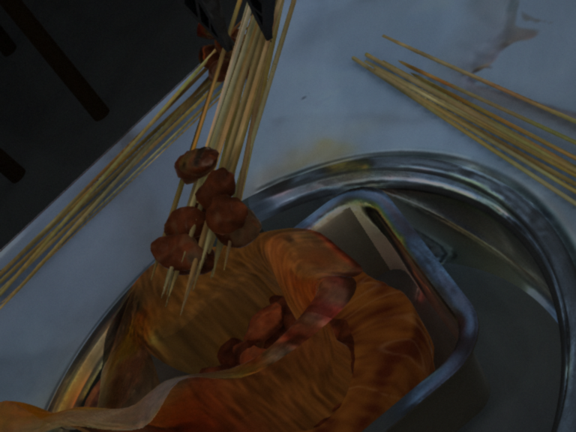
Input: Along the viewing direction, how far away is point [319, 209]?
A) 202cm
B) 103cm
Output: B)
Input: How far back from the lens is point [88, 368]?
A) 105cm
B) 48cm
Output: A)
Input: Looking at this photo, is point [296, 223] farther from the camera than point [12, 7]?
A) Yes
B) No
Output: B)
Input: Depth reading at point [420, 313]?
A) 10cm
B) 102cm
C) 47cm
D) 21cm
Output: B)
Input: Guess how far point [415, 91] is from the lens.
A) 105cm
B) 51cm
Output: A)
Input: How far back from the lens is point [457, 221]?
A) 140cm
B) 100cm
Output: B)
